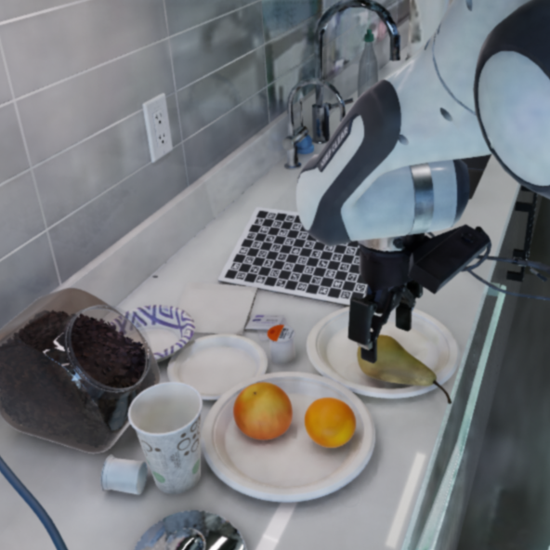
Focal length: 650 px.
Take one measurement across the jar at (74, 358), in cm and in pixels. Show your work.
True size ≈ 21.5 cm
Edges: (22, 432), (113, 305)
Size in the image = √((113 − 22)² + (432 − 305)²) = 156 px
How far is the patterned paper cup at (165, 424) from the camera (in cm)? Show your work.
True size ≈ 13.1 cm
Edges: (165, 382), (165, 492)
Size in the image = 492 − 382 = 110 px
Depth = focal length × true size / size in the image = 650 × 13.1 / 110 = 77.4 cm
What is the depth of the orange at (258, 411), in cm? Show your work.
True size ≈ 7.7 cm
Edges: (233, 411), (292, 411)
Size in the image = 292 − 233 = 59 px
Depth = focal length × true size / size in the image = 650 × 7.7 / 59 = 84.8 cm
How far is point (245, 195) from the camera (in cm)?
153.7
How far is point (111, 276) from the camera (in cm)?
114.2
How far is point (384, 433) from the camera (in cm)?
84.8
